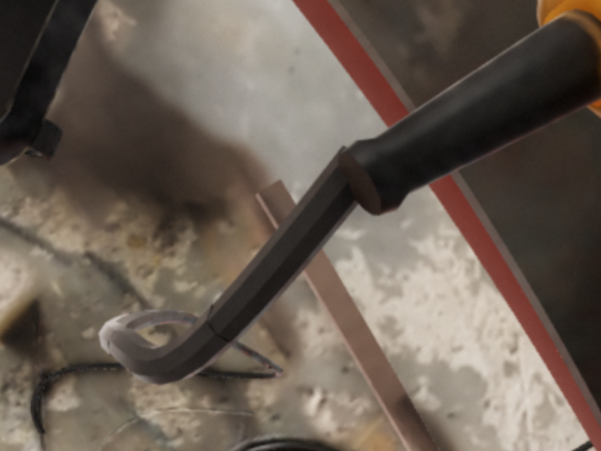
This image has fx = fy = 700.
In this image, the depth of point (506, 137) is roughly 13.3 centimeters.
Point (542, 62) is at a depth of 13.3 centimeters.
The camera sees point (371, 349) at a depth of 104.9 centimeters.
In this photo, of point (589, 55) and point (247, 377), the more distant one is point (247, 377).
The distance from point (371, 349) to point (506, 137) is 94.1 centimeters.
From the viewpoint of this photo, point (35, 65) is 78.2 centimeters away.
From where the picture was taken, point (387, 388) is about 105.0 centimeters away.
